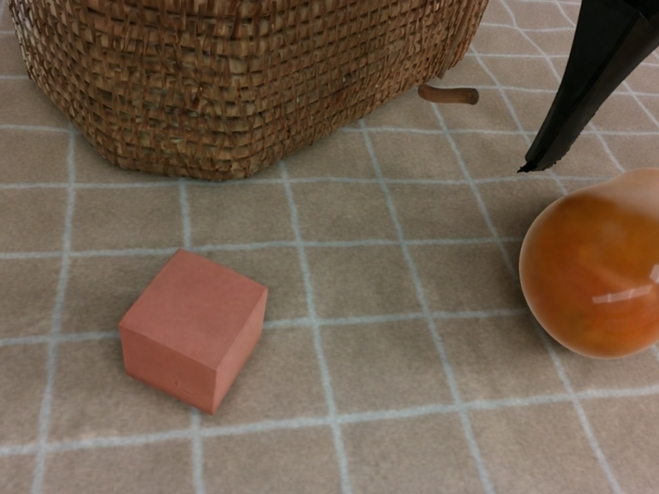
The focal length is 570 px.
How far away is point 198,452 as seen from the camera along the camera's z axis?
0.598ft

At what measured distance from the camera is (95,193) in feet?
0.794

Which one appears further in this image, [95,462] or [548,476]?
[548,476]

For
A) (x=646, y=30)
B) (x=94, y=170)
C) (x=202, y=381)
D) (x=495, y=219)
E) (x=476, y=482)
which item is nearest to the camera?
(x=202, y=381)

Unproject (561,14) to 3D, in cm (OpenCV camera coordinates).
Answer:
(17.3, -17.4, 43.5)

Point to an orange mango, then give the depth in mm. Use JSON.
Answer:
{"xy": [618, 243], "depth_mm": 198}

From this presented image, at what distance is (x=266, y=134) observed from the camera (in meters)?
0.249

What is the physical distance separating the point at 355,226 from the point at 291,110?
59 millimetres

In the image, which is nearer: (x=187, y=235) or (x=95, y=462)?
(x=95, y=462)

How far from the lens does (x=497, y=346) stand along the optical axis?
0.231 metres

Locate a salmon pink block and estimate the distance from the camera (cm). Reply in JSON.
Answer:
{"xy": [171, 318], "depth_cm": 17.2}

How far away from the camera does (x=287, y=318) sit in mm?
220

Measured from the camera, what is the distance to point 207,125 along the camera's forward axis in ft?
0.757

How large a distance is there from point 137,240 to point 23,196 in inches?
2.12

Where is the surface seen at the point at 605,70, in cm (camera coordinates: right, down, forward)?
(10.3, -6.6, 21.9)

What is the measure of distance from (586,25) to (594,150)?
13.0 cm

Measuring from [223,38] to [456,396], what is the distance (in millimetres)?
157

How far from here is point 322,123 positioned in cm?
27.7

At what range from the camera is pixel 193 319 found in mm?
173
